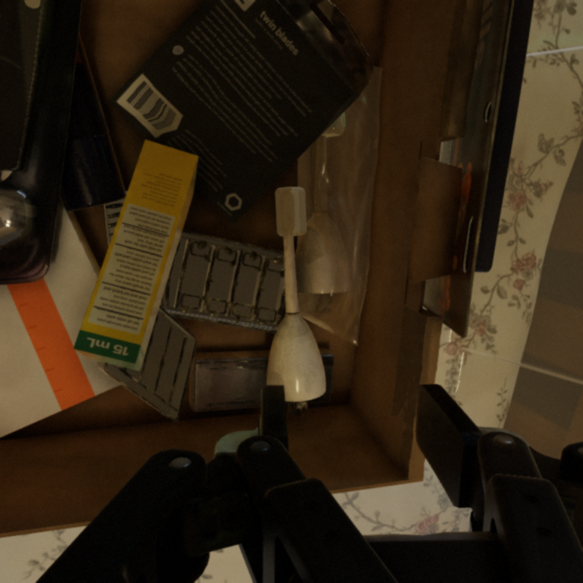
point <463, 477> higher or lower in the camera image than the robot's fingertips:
lower
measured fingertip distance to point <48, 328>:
0.17m
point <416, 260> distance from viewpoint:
0.22m
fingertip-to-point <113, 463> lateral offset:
0.11m left
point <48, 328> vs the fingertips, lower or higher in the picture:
higher
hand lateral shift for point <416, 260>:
0.04m right
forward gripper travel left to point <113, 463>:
0.09m
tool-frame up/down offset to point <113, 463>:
0.07m down
